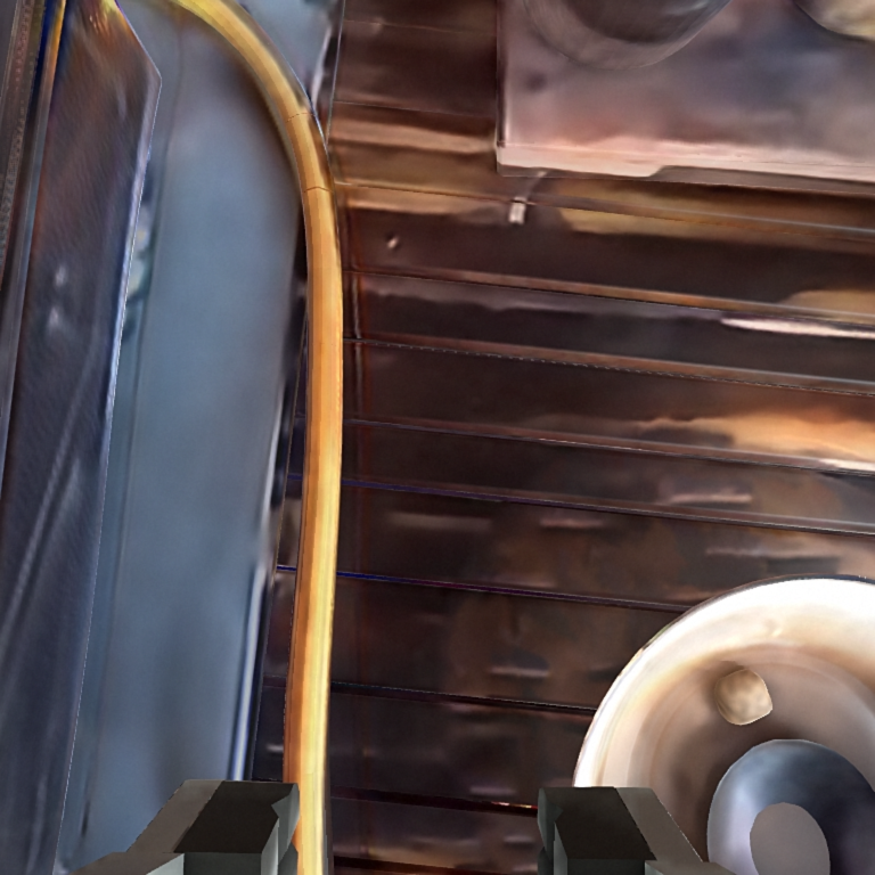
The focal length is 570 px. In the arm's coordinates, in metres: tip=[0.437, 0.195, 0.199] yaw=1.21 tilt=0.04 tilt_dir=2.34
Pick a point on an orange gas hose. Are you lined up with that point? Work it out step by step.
Orange gas hose: at (309, 841)
Spot straight below the gripper: (424, 592)
Gap right in the picture ≈ -0.040 m
Gap up in the picture ≈ -0.083 m
Picture right, in the arm's axes = (cos(yaw), sin(yaw)) = (cos(1.21), sin(1.21)) = (0.353, 0.936)
Picture up, in the arm's axes = (-sin(yaw), cos(yaw)) = (-0.936, 0.353)
Move = gap right · picture right + gap up · picture up = -0.040 · (0.353, 0.936) + (-0.083) · (-0.936, 0.353) = (0.064, -0.067) m
Goal = tip + move = (0.437, 0.195) + (0.064, -0.067) = (0.501, 0.128) m
Distance to move = √(0.064² + (-0.067)²) = 0.093 m
Lined up (within 0.02 m)? 0.093 ≥ 0.02, so no
